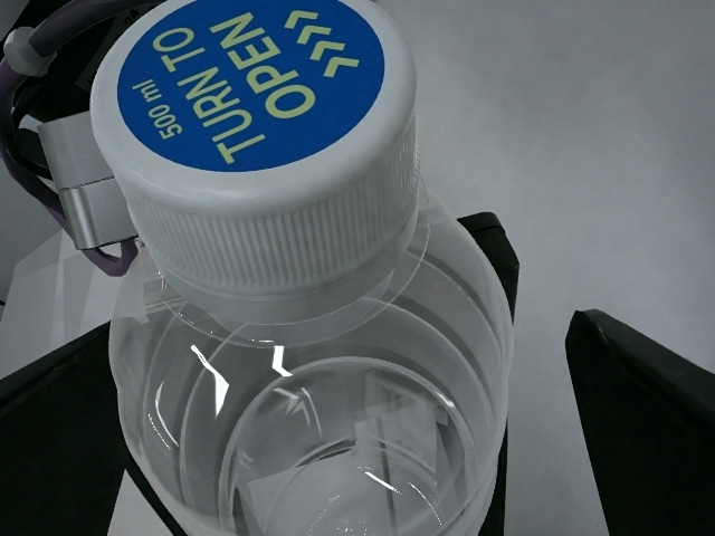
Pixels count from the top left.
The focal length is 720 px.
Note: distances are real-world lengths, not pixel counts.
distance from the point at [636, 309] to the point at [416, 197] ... 403 mm
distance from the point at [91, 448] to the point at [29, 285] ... 961 mm
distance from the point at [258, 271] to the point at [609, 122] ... 485 mm
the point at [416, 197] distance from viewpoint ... 74 mm
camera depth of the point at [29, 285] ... 993 mm
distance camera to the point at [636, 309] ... 441 mm
